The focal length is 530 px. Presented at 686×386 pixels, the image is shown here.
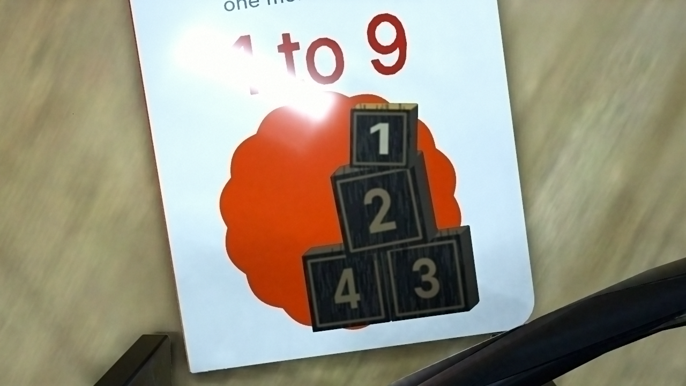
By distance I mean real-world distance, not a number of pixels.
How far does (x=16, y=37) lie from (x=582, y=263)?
16.6 centimetres

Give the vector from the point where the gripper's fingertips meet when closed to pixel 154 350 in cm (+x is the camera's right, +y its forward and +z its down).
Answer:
(-4.3, -2.5, -0.8)

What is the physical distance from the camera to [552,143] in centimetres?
14.5

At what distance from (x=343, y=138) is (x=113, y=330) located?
0.084 m

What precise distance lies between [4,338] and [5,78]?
7.2cm

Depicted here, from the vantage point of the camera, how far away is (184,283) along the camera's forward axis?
13.4 cm

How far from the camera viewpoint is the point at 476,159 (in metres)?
0.130

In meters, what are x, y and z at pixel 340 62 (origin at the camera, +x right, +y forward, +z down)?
(-0.001, 0.130, -0.032)

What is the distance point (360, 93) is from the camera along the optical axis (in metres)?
0.130

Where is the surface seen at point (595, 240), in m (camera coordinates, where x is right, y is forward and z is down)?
(0.070, 0.146, 0.013)

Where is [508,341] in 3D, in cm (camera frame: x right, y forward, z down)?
(1.3, 4.2, 1.2)

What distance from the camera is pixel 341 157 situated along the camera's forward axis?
13.1cm

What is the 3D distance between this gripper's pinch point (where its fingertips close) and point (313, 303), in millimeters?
31

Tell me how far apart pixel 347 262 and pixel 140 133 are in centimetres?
6.6

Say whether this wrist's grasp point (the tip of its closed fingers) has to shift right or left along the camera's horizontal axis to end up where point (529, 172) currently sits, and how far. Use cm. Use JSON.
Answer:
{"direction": "right", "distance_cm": 5.4}

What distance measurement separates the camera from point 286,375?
148mm

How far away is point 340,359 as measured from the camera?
0.486 feet

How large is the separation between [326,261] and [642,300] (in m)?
0.098

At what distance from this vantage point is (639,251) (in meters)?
0.147

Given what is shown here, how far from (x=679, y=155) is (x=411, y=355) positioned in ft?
0.300

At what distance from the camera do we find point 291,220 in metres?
0.132
